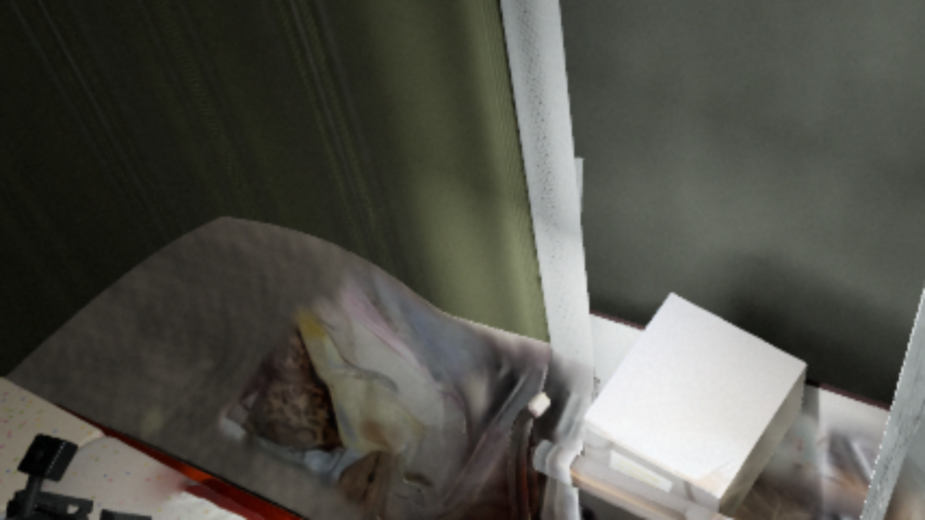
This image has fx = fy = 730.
What does the white storage box at (700, 440) measure across?
(1) 31.2 centimeters (2) 18.2 centimeters
(2) 18.2 centimeters
closer one? the white storage box at (700, 440) / the pleated curtain at (533, 59)
(1) the pleated curtain (2) the white storage box
(1) the pleated curtain
